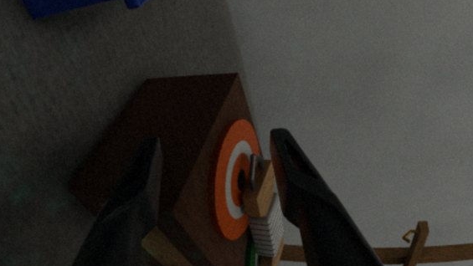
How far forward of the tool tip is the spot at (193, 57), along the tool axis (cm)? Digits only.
16.5
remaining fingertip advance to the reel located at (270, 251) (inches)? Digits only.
0.7
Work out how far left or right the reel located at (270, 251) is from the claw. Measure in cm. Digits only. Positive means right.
3.1
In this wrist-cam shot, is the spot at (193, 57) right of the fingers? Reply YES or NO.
NO.
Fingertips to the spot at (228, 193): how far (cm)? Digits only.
5.5
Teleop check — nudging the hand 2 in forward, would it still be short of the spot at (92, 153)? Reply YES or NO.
NO.
